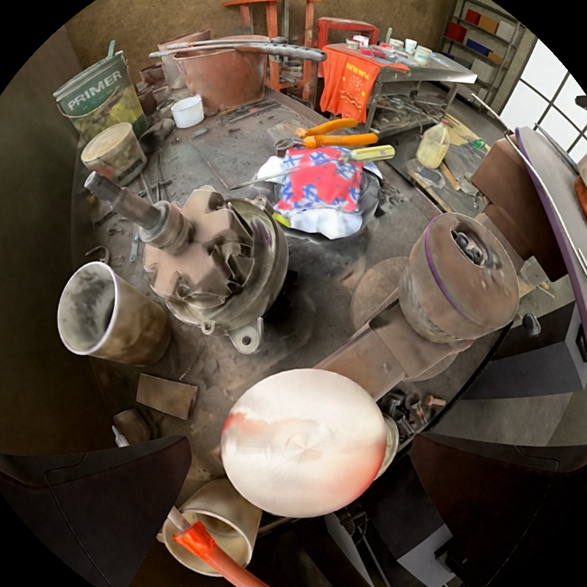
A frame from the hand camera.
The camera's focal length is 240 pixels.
(1) Could you work out the distance between the orange handled pliers at (312, 143) and the open metal can at (100, 309) (inches)? Round it. Write numbers in words.
Solution: Thirteen inches
(2) Could you work out the distance between the round drum at (449, 288) and the alternator rotor at (204, 256) (inches)? Round it. Write numbers in words.
Solution: Six inches
(3) Could you work out the distance between point (226, 150) and point (173, 281) (inches)? Round it. Write numbers in words.
Solution: Twelve inches
(4) Could you work out the distance between point (171, 298) and point (199, 107) (inches)? Round it. Write numbers in words.
Solution: Eighteen inches
(5) Could you work out the distance between point (501, 410) and point (281, 97) (inches)? Round it. Write numbers in words.
Solution: Sixty-eight inches
(6) Depth estimate for the open metal can at (100, 309), please. [inches] Round it. Write numbers in words.
Solution: Nine inches
(7) How far from the camera would you say the round drum at (449, 288) is (inches)? Round it. Write numbers in words.
Solution: Three inches
